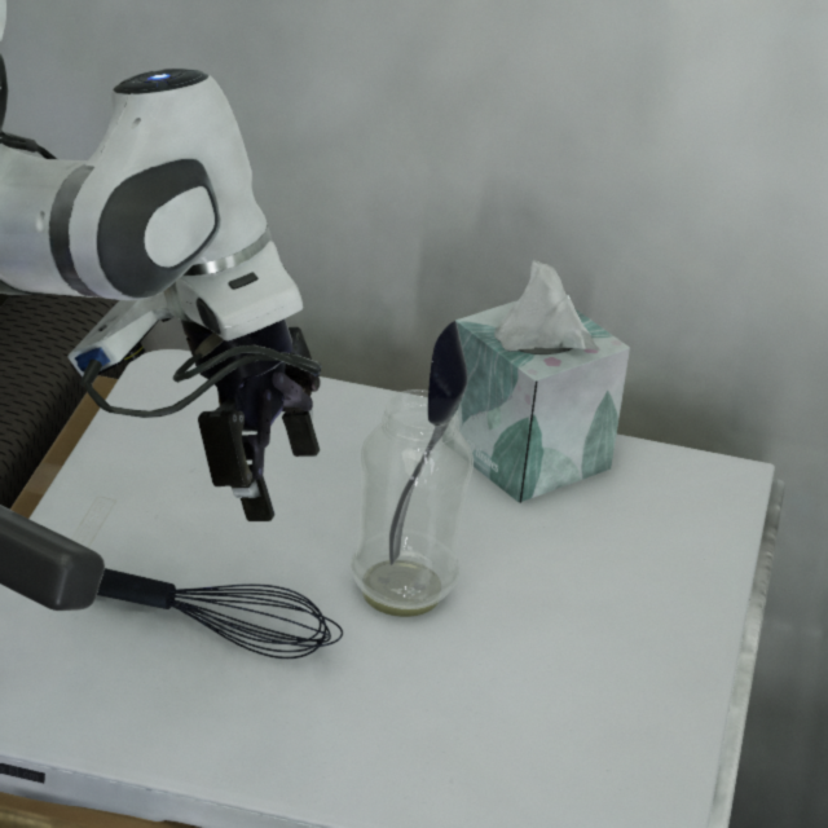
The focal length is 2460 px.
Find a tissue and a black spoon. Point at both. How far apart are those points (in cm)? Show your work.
Tissue: at (545, 326), depth ≈ 213.3 cm
Black spoon: at (450, 361), depth ≈ 188.9 cm
Offset in the image plane ≈ 9.2 cm
Depth offset = 213.3 - 188.9 = 24.4 cm
Total distance = √(offset in the image plane² + depth offset²) = √(9.2² + 24.4²) = 26.1 cm
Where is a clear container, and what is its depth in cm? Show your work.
Pixel: (396, 560)
Opposite edges: (403, 609), (422, 389)
Apparent size = √((422 - 403)² + (609 - 389)²) = 221 px
Physical size ≈ 17.9 cm
Distance from the camera = focal length · physical size / apparent size = 2460 · 17.9 / 221 = 199.2 cm
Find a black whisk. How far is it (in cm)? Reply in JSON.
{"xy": [113, 586], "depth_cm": 197.4}
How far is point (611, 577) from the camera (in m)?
2.083
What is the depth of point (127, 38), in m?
2.408
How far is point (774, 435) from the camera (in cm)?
246.9
